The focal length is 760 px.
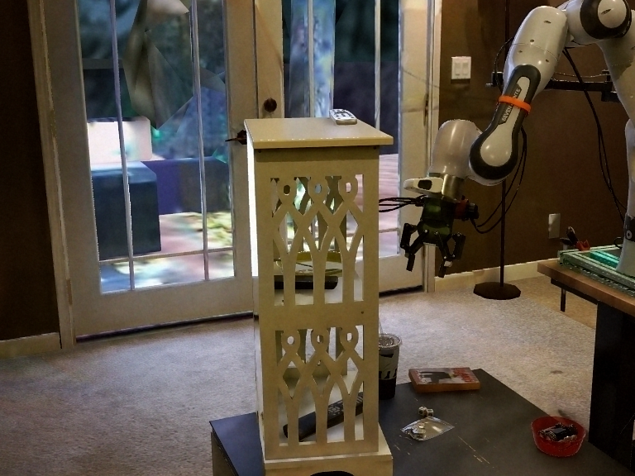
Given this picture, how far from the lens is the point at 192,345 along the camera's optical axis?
3374 mm

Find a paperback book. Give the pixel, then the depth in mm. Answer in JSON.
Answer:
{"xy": [460, 378], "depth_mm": 2060}

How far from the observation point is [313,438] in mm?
1629

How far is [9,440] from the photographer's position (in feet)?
8.49

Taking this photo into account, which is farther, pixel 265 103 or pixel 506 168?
pixel 265 103

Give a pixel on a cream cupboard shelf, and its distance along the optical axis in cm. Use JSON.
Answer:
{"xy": [364, 449], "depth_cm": 156.6}

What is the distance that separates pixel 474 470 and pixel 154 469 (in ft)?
3.79

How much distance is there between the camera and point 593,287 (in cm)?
189.6

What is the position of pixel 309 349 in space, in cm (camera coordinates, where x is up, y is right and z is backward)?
(-48.6, -3.4, -331.9)

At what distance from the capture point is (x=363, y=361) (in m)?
1.52

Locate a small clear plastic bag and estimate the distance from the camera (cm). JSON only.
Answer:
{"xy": [428, 429], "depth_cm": 180.5}

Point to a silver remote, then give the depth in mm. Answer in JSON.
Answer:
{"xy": [350, 119], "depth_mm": 1606}

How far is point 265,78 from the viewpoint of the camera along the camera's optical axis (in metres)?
3.46

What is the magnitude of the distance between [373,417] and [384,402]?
1.436ft

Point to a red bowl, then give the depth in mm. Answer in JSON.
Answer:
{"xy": [546, 446], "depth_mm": 1703}

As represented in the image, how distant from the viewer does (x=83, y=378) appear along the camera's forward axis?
306.5 cm

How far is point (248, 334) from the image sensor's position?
349.7 centimetres

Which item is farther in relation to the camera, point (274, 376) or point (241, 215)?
point (241, 215)

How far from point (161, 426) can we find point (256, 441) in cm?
98.4

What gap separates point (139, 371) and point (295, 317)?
182.5 centimetres

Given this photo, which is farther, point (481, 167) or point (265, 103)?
point (265, 103)

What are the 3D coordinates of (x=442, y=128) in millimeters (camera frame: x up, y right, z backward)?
(243, 278, -1686)
